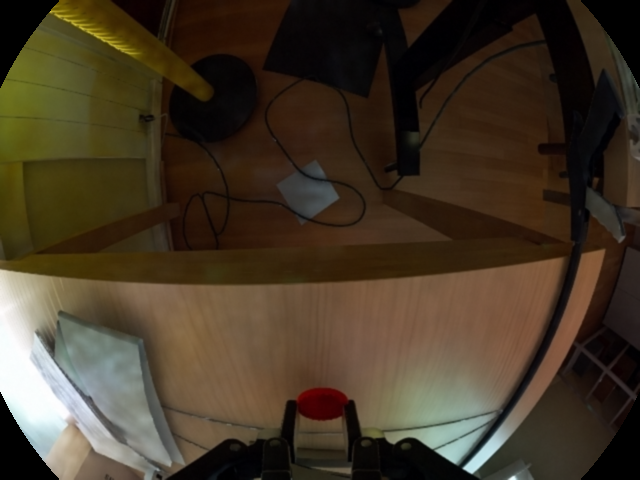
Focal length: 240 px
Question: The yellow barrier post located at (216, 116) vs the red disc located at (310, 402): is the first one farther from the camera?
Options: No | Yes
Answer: Yes

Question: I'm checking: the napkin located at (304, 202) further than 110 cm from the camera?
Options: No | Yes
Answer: No

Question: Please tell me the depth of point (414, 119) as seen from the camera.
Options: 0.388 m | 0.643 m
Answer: 0.643 m

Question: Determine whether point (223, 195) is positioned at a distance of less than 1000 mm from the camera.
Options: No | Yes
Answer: Yes

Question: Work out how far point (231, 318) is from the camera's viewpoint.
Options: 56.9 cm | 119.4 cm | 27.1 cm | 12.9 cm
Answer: 12.9 cm

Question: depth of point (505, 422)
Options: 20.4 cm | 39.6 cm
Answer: 20.4 cm

